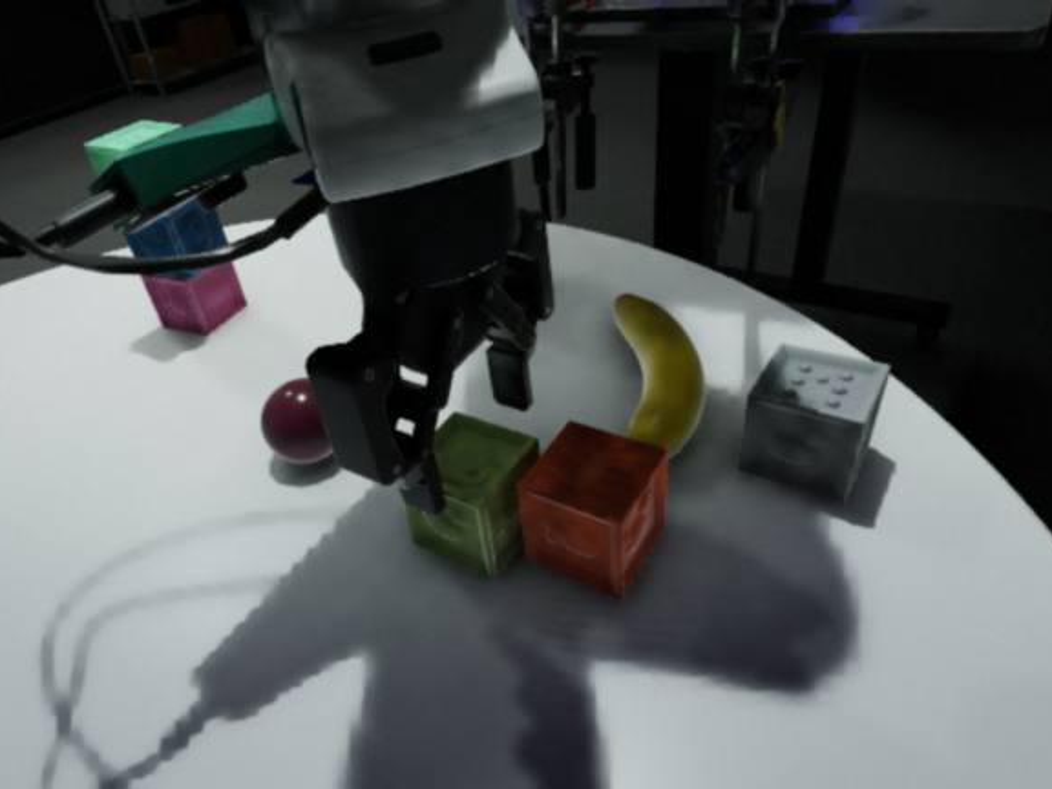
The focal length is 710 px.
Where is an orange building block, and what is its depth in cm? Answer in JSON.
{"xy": [612, 504], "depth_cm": 32.1}
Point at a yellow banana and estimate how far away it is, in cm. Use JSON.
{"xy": [680, 364], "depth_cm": 42.2}
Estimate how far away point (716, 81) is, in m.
0.74
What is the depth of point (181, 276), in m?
0.57
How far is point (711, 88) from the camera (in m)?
0.74
